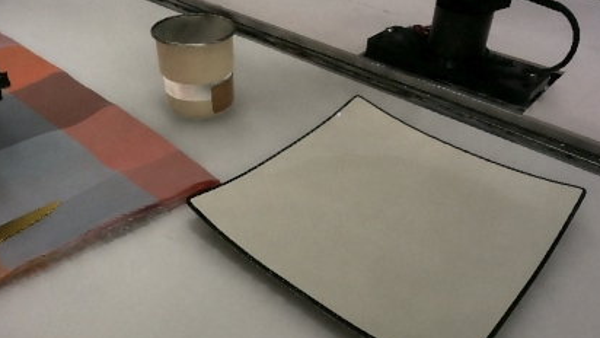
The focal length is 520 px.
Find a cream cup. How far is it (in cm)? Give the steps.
Pixel: (207, 37)
Edges: (192, 13), (192, 118)
Span in pixels = 118 − 13 = 105 px
Physical span ≈ 10.6 cm
Depth = focal length × physical span / span in pixels = 520 × 10.6 / 105 = 52.5 cm
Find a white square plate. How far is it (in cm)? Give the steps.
Pixel: (408, 214)
Edges: (283, 148), (525, 293)
Span in pixels = √((525 − 283)² + (293 − 148)²) = 282 px
Physical span ≈ 21.7 cm
Depth = focal length × physical span / span in pixels = 520 × 21.7 / 282 = 40.0 cm
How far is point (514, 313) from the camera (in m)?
0.33
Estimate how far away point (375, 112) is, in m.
0.48
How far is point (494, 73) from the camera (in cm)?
55.7
